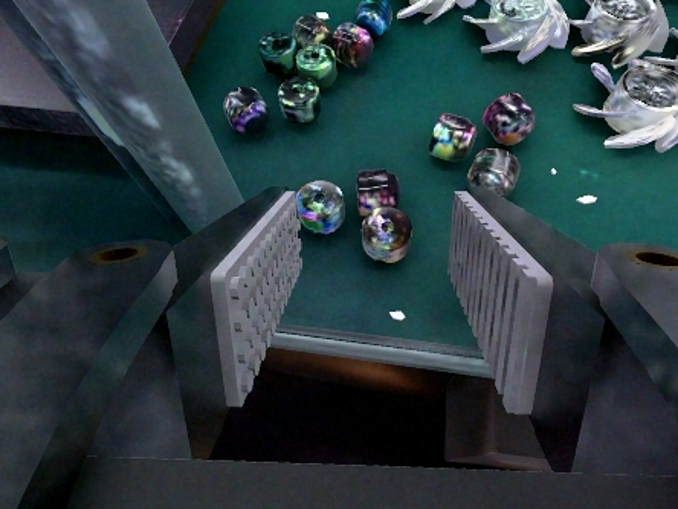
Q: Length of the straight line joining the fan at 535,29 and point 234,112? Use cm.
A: 15.4
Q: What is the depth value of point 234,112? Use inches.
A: 7.5
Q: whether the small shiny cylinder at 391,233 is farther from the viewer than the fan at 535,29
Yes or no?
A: No
